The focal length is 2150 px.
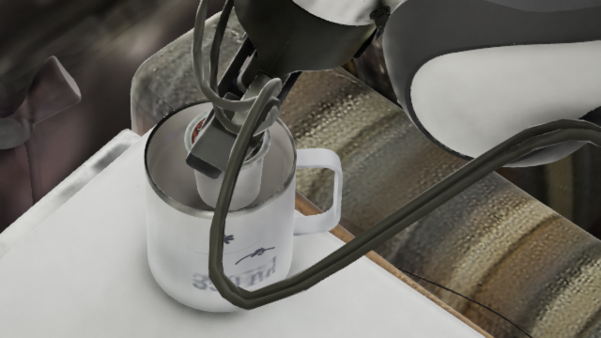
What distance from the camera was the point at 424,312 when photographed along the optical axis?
1.313 meters

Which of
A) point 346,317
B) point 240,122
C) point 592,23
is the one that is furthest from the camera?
point 346,317

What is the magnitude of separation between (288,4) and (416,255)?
1.195 ft

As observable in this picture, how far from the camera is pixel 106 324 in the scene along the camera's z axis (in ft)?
4.252

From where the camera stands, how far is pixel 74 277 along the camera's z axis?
1317 millimetres

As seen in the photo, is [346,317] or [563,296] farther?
[563,296]

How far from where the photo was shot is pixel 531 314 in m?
1.382

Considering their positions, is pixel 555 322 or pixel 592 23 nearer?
pixel 592 23

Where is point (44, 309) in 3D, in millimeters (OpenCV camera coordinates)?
(-155, 85, 1301)

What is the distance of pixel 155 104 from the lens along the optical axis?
1486 mm

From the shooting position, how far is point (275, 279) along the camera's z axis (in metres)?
1.302

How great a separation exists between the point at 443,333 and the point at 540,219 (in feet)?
0.532

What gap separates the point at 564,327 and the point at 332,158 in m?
0.213

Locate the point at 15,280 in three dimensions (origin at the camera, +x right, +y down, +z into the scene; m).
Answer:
(-0.174, 0.068, 1.314)

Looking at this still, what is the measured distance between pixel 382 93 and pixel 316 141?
78mm

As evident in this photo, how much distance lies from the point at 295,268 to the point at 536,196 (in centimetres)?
29.8

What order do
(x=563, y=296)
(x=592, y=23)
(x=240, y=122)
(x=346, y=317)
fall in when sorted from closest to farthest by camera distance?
(x=592, y=23) < (x=240, y=122) < (x=346, y=317) < (x=563, y=296)

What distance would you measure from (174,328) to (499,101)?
415 millimetres

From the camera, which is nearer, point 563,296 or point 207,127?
point 207,127

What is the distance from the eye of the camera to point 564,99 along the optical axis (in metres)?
0.928

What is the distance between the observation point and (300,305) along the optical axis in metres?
1.312

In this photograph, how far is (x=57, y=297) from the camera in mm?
1307

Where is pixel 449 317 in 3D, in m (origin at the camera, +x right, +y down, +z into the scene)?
(0.091, 0.091, 1.311)
